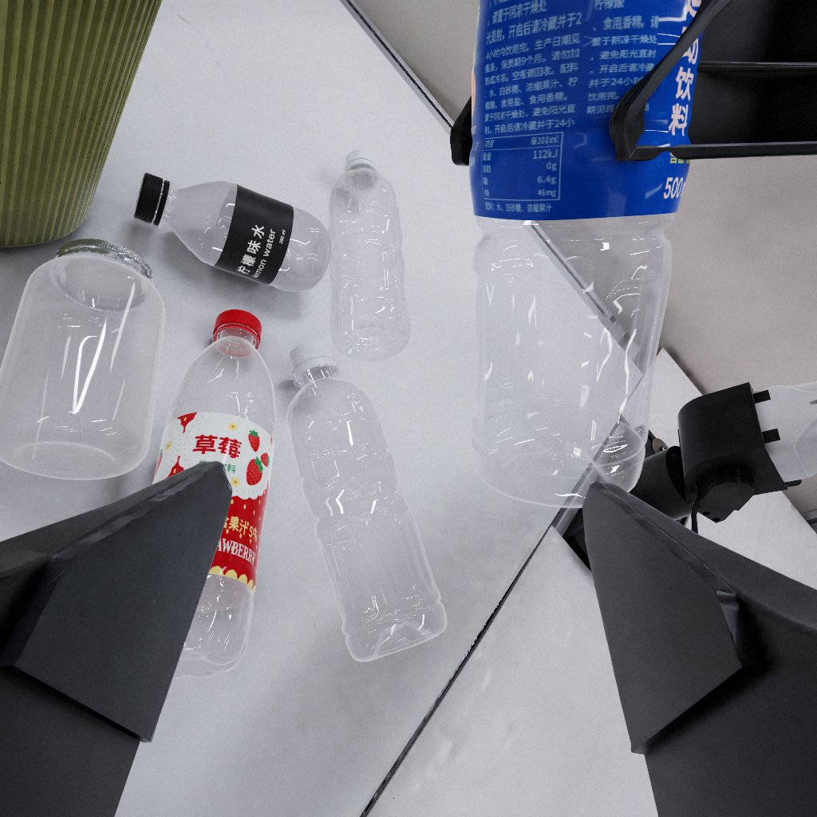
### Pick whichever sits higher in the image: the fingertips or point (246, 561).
The fingertips.

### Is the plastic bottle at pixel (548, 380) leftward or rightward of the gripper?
Right.

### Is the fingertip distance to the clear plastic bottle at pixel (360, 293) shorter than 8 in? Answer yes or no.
No.

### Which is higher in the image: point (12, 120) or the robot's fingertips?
Point (12, 120).

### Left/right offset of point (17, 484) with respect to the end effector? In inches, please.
8.3 in left.

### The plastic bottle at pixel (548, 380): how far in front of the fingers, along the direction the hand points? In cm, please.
4.7 cm.

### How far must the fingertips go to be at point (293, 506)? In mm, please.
270 mm.

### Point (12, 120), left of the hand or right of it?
Left.

